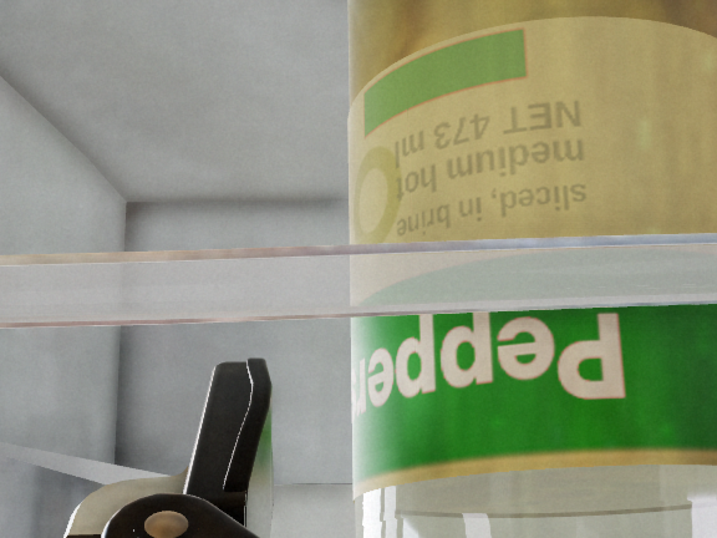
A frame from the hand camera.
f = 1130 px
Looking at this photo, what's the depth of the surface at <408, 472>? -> 16 cm
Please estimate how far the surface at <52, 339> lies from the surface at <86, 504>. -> 18 cm
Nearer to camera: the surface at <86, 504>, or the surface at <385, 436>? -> The surface at <86, 504>
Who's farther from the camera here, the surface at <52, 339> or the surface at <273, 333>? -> The surface at <273, 333>
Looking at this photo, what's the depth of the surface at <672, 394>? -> 15 cm
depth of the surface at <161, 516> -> 11 cm
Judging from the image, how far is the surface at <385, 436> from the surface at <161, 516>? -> 6 cm
